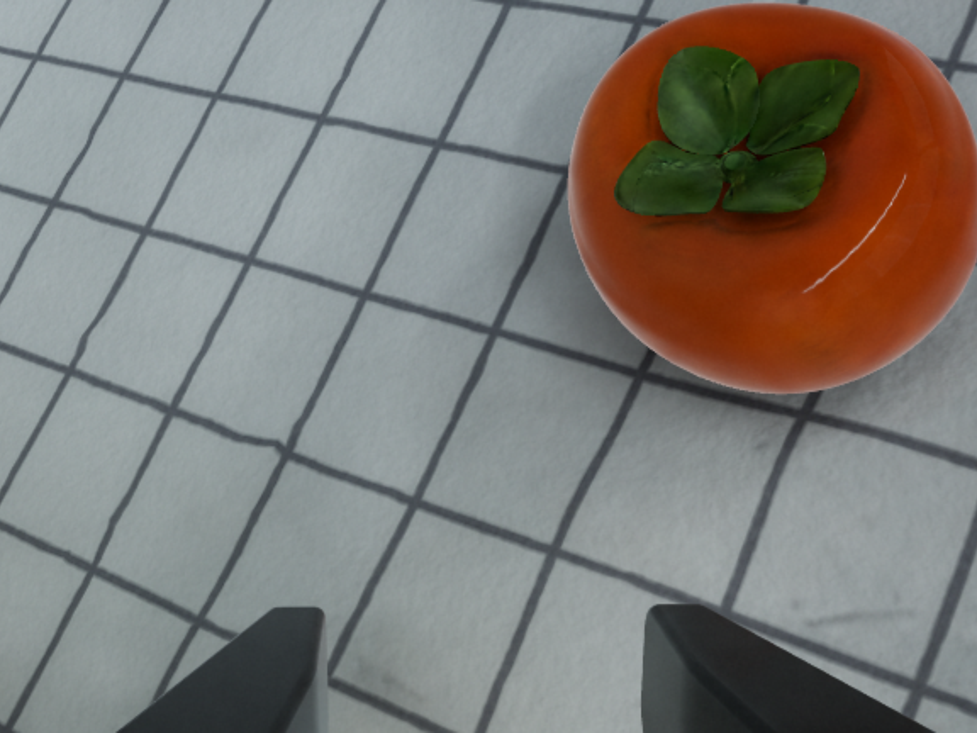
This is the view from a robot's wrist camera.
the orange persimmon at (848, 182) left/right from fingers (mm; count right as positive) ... +80
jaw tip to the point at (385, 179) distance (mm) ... 279
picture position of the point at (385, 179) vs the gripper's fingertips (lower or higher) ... higher
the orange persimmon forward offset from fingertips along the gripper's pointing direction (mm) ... 165
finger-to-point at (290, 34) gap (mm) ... 329
